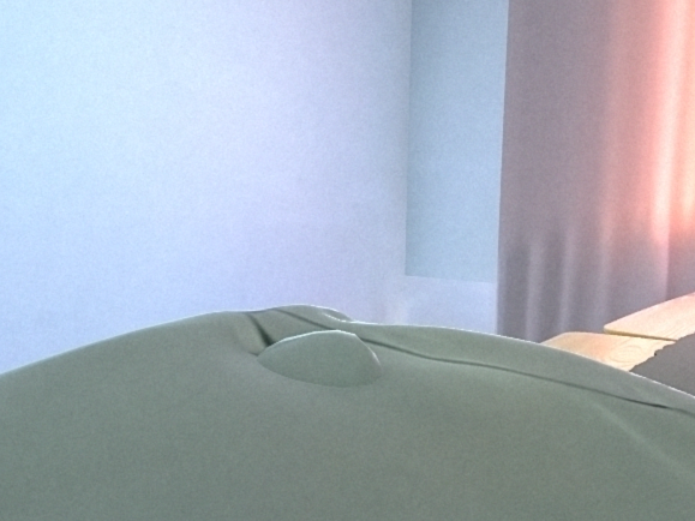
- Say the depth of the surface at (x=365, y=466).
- 16.2 centimetres.
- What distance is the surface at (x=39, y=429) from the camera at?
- 18.0 centimetres.
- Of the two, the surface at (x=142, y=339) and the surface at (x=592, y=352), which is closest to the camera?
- The surface at (x=142, y=339).
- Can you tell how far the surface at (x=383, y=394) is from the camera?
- 22.9 centimetres.
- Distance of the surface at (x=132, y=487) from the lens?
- 14.0 centimetres.
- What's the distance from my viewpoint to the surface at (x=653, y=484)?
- 18.5 centimetres.
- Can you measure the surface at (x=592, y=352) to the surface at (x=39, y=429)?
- 78.4 centimetres.
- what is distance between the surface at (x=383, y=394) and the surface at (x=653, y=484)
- 10.6 centimetres.
